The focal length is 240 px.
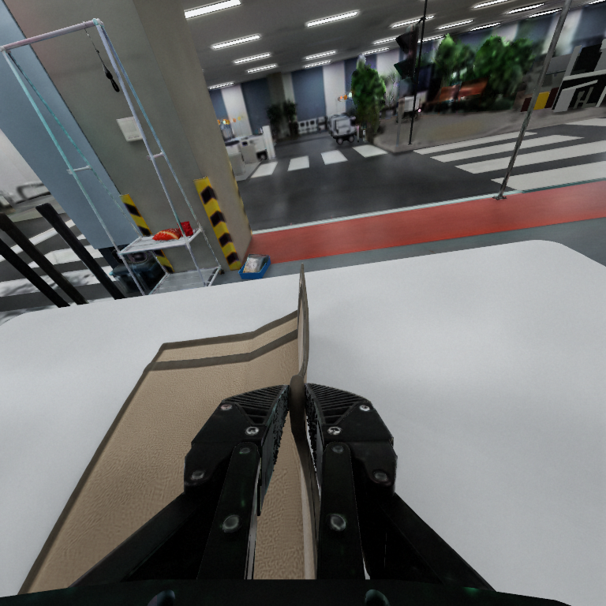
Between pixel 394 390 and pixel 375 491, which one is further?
pixel 394 390

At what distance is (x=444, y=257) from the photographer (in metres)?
0.469

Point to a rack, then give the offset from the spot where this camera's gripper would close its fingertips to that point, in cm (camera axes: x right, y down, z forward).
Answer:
[201,277], offset (-78.2, -25.9, 167.1)

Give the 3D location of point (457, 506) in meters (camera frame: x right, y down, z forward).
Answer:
(0.128, 0.169, 0.196)

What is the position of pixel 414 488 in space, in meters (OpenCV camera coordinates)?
(0.099, 0.164, 0.209)

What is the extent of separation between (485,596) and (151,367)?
0.423 meters

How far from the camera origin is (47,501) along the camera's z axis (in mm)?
247

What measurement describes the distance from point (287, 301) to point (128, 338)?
0.982ft

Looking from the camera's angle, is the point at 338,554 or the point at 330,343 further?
the point at 330,343

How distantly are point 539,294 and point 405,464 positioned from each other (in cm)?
33.6

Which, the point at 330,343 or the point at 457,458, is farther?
the point at 330,343

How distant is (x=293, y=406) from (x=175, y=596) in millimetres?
117

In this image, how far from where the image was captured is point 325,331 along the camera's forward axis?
36.9 cm

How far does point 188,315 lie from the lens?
457 mm

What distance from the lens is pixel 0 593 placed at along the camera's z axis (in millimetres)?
199

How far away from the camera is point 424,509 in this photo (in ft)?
0.648

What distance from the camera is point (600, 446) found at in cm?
21.1

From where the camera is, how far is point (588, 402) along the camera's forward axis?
0.239 metres
